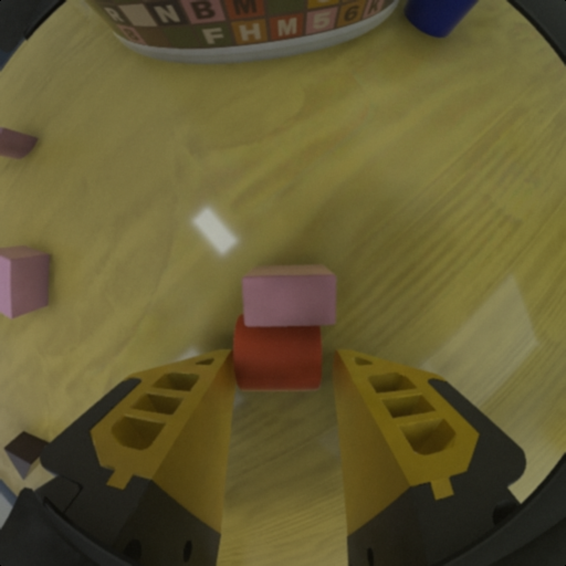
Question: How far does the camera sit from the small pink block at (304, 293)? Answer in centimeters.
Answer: 8.0 centimetres

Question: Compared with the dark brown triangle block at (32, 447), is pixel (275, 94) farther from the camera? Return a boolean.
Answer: False

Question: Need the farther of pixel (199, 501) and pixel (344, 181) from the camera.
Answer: Pixel (344, 181)

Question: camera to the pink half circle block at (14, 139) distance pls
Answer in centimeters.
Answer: 8.1 centimetres

